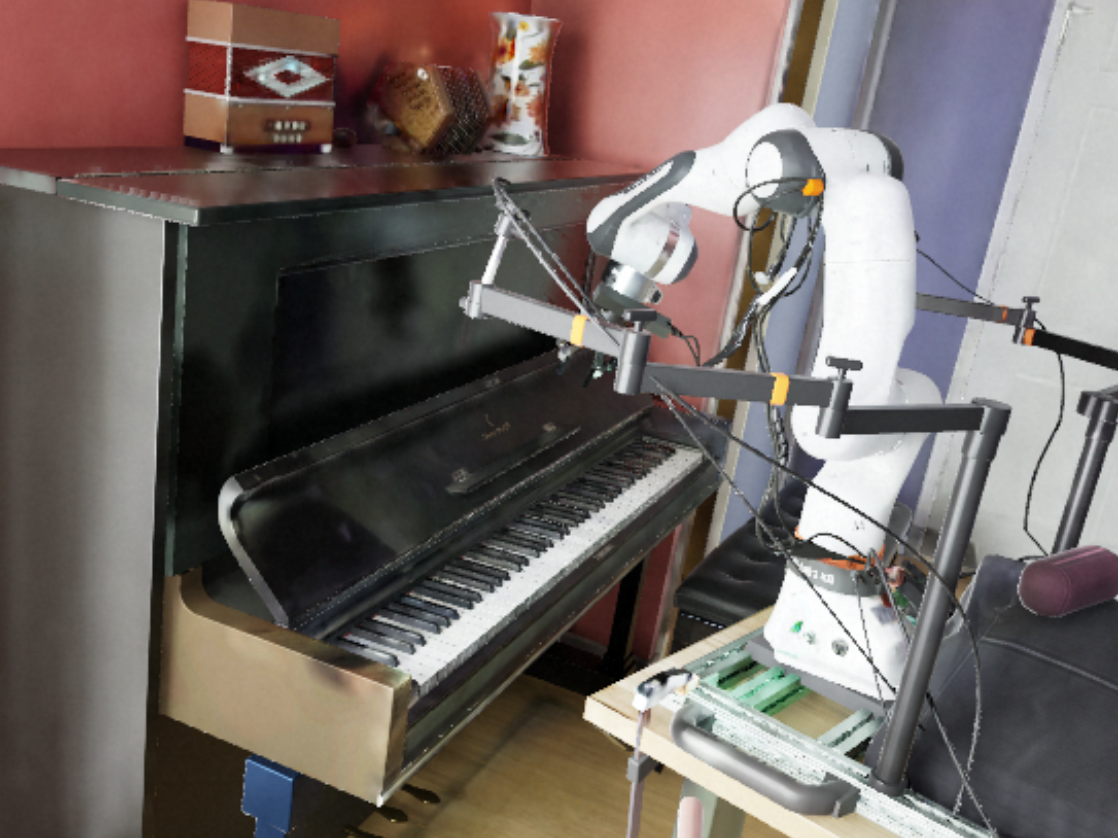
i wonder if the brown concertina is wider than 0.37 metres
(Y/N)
N
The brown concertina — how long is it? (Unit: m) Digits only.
0.24
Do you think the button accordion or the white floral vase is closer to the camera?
button accordion
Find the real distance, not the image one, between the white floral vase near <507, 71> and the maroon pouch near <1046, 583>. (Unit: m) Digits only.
1.54
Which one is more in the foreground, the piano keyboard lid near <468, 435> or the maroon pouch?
maroon pouch
